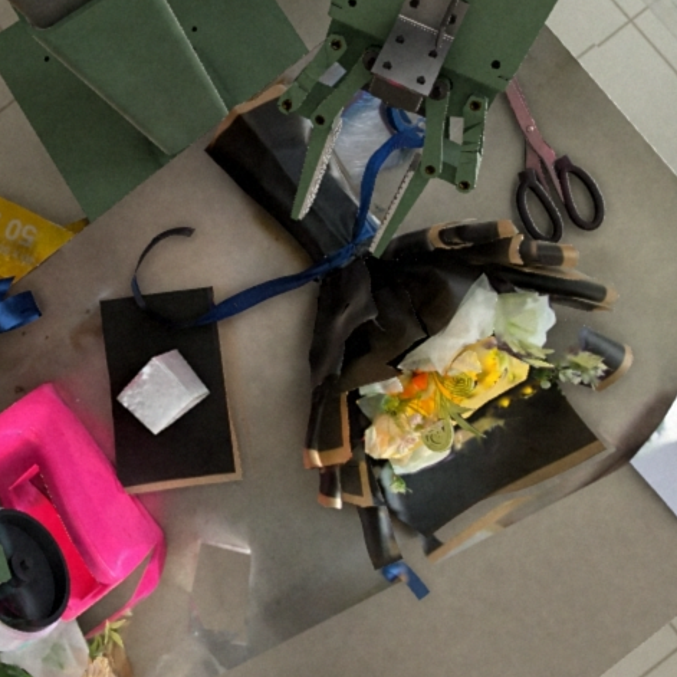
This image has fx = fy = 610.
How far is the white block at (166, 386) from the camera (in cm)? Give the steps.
Physical span ≈ 6.8 cm
Edges: (133, 413), (190, 368)
Span in pixels = √((190 − 133)² + (413 − 368)²) = 73 px
Distance from the camera = focal length × physical span / span in pixels = 610 × 6.8 / 73 = 56.8 cm
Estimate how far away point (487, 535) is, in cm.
56.0
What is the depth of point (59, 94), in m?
1.213
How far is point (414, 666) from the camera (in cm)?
55.5
